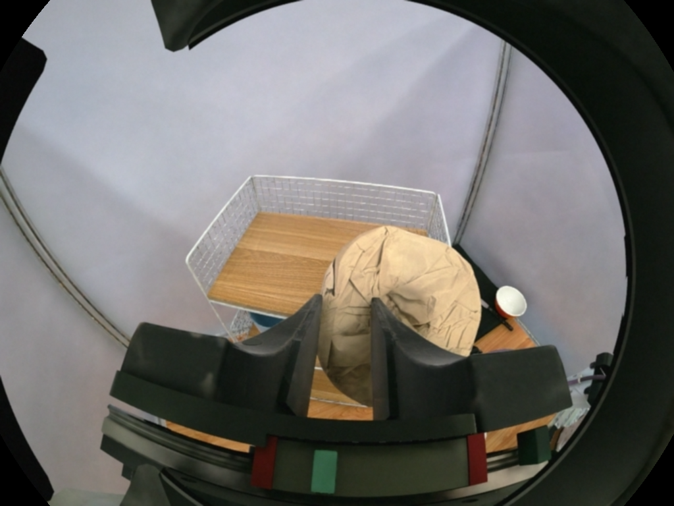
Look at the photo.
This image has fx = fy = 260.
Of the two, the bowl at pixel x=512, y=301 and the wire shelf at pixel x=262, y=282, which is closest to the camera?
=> The wire shelf.
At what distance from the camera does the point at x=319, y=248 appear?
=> 38.0 cm.
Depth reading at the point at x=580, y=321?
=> 53.1 cm.
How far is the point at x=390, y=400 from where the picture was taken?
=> 7.5 cm.
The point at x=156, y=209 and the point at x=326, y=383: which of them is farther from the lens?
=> The point at x=326, y=383.
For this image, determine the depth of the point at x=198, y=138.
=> 38.2 cm.
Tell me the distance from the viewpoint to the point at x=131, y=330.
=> 56.7 cm.
